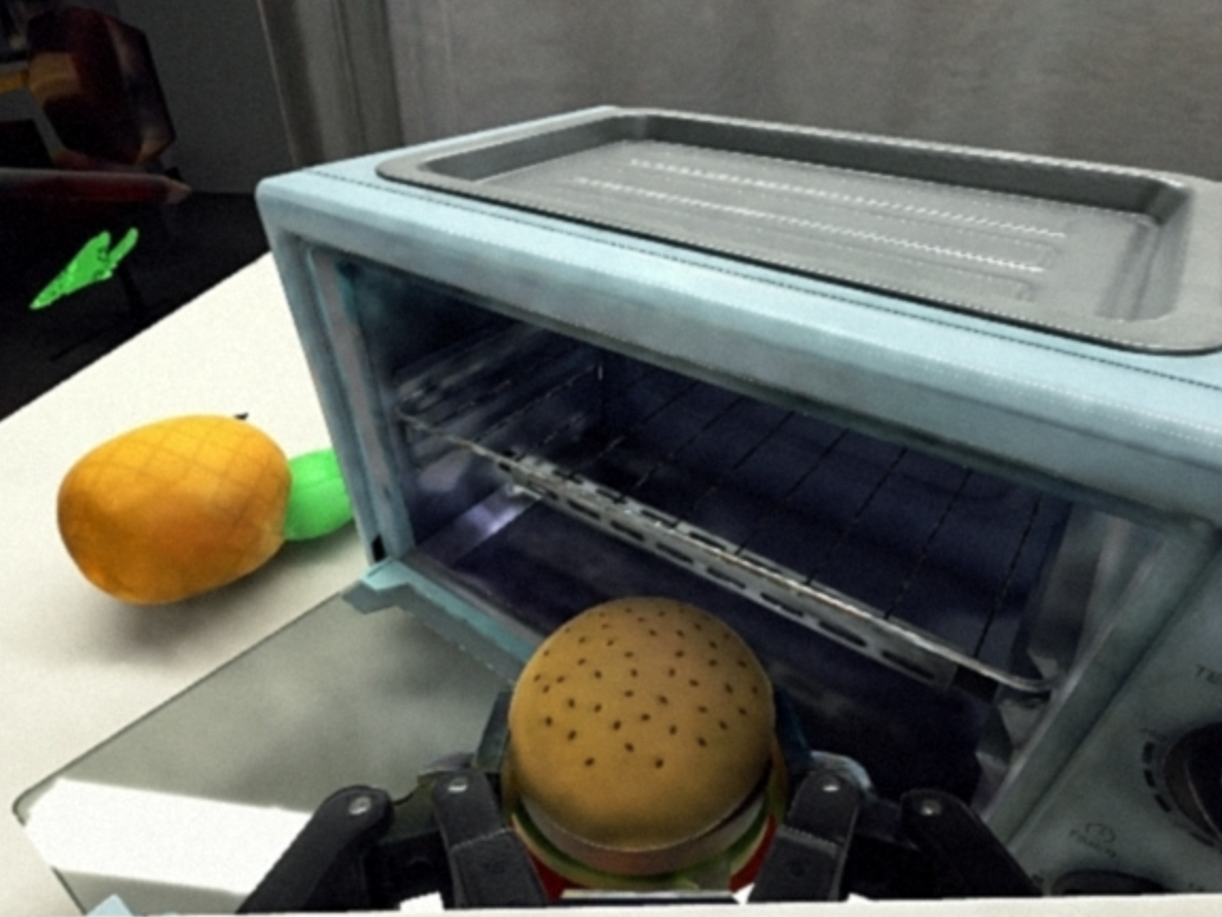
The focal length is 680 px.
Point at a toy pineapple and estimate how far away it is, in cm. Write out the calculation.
Position in the image: (145, 541)
Opposite edges: (171, 417), (226, 582)
Size in pixels = sqrt((226 - 171)**2 + (582 - 417)**2) = 174 px
Physical size ~ 8.1 cm
Distance from the camera = focal length * physical size / size in pixels = 680 * 8.1 / 174 = 31.7 cm
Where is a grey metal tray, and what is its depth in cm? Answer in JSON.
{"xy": [865, 204], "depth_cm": 22.2}
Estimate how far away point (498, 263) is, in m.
0.17
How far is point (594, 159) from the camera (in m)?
0.27
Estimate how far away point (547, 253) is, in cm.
15.9
